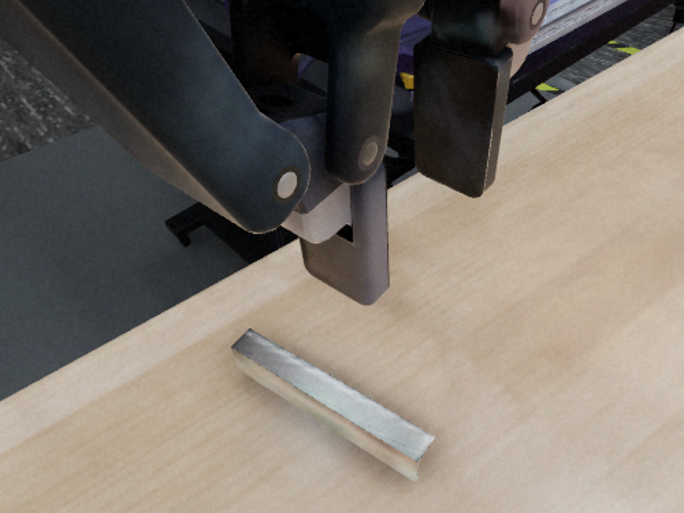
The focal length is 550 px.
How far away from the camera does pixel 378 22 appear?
7.6 cm

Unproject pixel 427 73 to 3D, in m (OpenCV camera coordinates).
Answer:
(0.019, -0.041, 0.134)

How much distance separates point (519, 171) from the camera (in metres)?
0.223

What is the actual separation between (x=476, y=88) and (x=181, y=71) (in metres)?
0.084

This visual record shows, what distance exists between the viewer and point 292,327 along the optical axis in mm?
173

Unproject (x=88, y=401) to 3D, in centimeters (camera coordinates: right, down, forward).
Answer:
(-7.6, 4.4, 15.7)

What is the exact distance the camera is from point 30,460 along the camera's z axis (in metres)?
0.144

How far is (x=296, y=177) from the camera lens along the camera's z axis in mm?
80

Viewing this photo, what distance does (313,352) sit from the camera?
165 millimetres

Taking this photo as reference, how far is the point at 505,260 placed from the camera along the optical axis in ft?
0.620

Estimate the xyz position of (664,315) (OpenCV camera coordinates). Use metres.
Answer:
(0.097, 0.019, 0.169)

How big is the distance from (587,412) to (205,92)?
132mm

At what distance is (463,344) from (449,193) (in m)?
0.071

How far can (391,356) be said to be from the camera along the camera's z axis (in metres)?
0.163

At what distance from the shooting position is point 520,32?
0.380ft
